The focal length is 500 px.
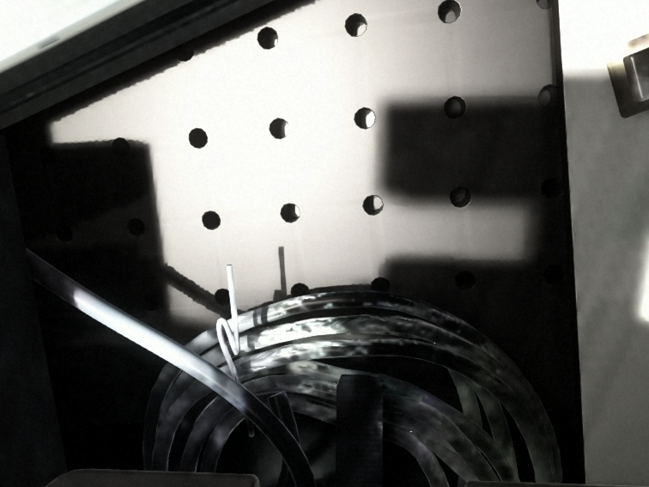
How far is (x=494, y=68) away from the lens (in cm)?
13.8

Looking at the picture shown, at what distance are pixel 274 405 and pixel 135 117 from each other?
0.10m

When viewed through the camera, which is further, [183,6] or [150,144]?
[150,144]

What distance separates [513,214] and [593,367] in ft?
0.18

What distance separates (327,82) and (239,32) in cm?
2.9

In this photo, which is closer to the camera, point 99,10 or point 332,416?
point 99,10

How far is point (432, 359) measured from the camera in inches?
5.38

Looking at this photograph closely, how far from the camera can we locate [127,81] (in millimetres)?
152

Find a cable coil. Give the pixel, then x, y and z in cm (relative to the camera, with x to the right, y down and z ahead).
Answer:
[459,438], at (3.7, 5.4, 13.9)

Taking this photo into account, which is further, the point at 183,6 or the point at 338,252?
the point at 338,252

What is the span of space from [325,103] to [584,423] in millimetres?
103

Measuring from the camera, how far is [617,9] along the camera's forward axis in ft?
0.28

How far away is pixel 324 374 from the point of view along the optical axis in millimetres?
151

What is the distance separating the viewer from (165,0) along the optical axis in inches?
4.39

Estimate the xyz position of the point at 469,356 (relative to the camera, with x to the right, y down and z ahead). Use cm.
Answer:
(4.1, 3.2, 14.2)

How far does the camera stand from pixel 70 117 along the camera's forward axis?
0.16m

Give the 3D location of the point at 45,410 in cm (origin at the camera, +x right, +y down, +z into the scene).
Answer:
(-7.1, 4.3, 12.9)

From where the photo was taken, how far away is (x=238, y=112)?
0.15 m
